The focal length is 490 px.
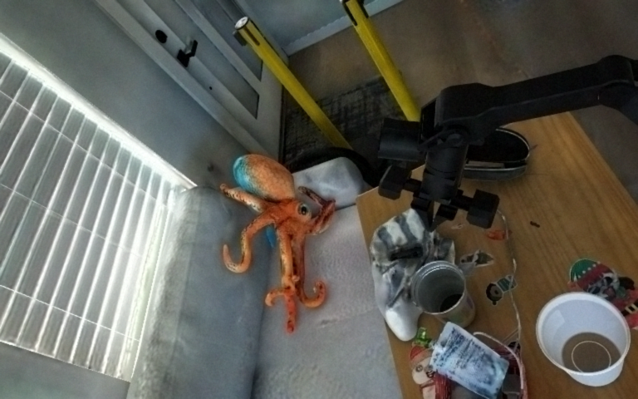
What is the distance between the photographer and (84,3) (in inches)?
72.91

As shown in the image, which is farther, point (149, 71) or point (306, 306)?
point (149, 71)

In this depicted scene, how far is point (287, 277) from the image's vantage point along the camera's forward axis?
5.476 ft

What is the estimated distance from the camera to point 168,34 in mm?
2271

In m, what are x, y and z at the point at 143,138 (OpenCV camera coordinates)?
(-0.695, -0.241, 1.920)

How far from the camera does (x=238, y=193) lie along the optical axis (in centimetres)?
181.7

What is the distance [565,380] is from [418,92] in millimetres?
2037

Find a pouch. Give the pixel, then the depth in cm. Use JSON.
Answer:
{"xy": [457, 352], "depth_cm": 78.1}

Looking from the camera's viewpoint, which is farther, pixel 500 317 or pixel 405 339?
pixel 405 339

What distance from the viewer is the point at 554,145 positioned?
0.99 m

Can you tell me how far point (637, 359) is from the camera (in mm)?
736

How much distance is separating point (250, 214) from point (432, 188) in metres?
1.30

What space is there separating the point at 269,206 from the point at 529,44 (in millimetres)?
1571

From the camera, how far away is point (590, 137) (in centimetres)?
197.4

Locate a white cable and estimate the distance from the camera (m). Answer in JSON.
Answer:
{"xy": [516, 344], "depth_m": 0.746}

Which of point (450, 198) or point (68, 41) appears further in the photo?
point (68, 41)

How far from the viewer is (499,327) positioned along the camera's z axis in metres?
0.86

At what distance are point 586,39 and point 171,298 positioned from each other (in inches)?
83.21

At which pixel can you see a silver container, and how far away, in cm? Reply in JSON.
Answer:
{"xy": [427, 293], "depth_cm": 88.9}

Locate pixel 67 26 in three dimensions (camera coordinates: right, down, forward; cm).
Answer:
(-90.4, -62.3, 174.6)
